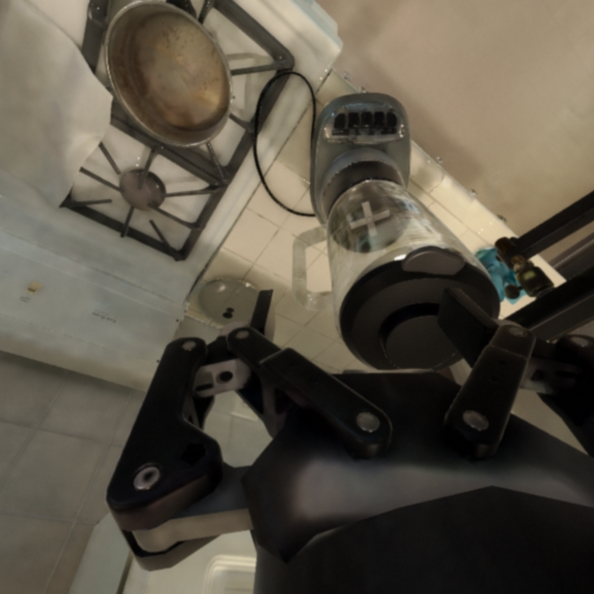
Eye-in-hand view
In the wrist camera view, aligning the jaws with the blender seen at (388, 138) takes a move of 9.4 cm right and 7.6 cm up.
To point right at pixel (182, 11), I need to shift 16.8 cm left and 20.8 cm up.
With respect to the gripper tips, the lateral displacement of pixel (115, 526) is 23.4 cm left.
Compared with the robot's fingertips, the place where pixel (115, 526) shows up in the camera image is lower.
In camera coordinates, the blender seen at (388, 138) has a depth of 43.3 cm.
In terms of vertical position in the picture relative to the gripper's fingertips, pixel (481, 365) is further down.
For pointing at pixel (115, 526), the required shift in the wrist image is down.
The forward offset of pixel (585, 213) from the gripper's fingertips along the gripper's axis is 21.6 cm.
